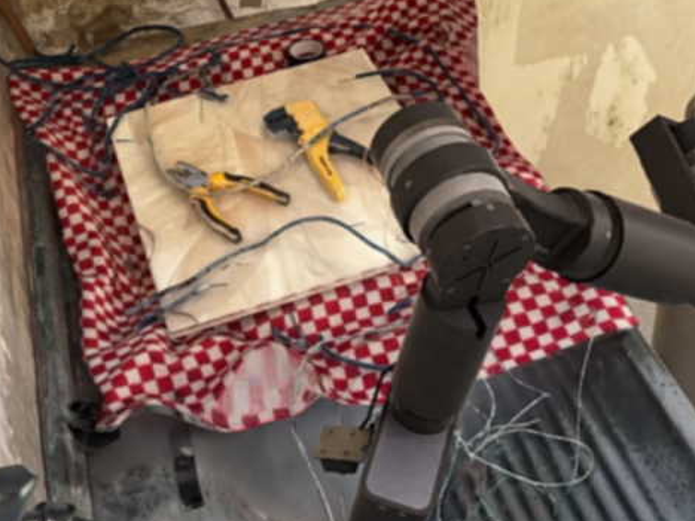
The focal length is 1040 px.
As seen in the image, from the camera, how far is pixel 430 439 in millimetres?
632

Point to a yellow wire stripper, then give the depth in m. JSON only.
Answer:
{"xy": [298, 125], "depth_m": 1.164}

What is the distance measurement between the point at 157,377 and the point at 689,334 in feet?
2.388

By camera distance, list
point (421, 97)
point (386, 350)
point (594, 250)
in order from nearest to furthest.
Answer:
point (594, 250) → point (386, 350) → point (421, 97)

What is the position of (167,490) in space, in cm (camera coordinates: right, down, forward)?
(-15.3, 19.5, 89.7)

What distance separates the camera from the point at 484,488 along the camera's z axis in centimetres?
95.4

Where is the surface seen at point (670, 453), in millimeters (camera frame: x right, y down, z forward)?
(269, 160, 868)

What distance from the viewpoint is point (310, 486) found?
3.304 ft

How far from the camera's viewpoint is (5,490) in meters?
0.535

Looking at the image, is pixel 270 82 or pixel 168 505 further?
pixel 270 82

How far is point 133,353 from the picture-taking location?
96.2 cm

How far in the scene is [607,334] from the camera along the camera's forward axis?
0.941 metres

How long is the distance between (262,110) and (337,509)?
18.57 inches

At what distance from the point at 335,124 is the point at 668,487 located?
0.527 meters

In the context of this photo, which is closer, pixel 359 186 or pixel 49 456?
pixel 49 456

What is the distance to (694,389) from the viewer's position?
139.3 centimetres

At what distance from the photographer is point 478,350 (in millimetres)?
571

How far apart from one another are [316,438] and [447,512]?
0.462 ft
